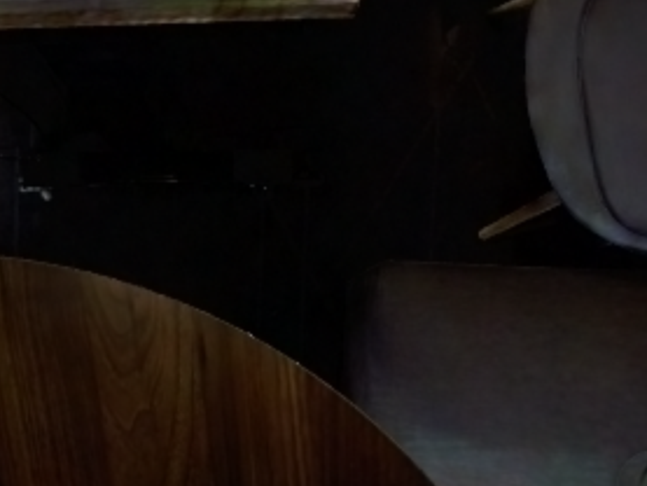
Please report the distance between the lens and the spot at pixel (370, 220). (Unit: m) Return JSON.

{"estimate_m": 1.44}

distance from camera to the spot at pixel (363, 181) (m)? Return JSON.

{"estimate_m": 1.45}

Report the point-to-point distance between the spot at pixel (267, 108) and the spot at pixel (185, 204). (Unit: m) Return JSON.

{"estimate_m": 0.32}

